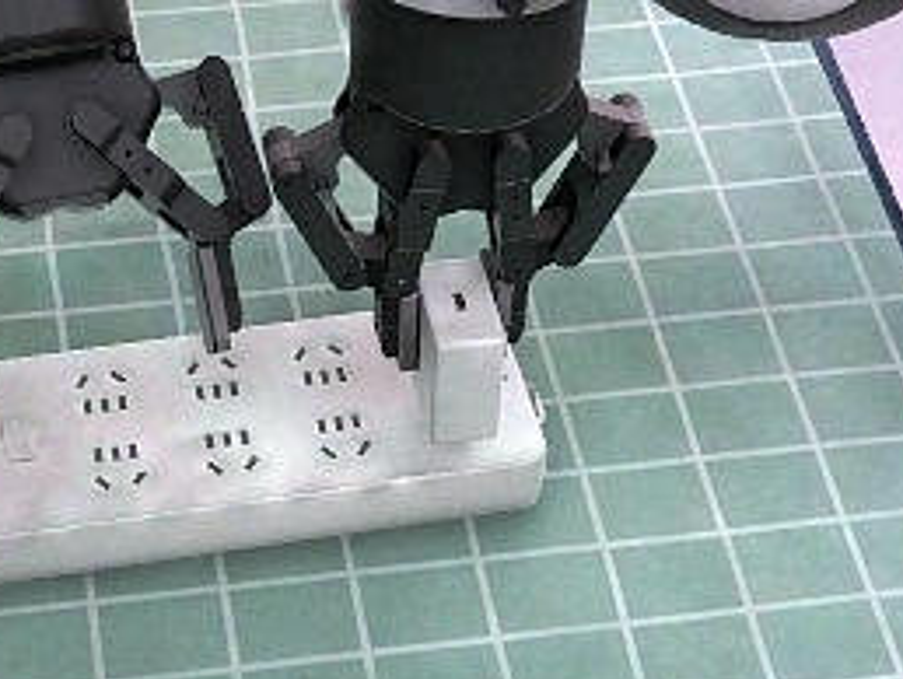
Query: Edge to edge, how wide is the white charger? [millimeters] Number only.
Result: 30
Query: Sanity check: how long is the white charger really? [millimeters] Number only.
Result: 66
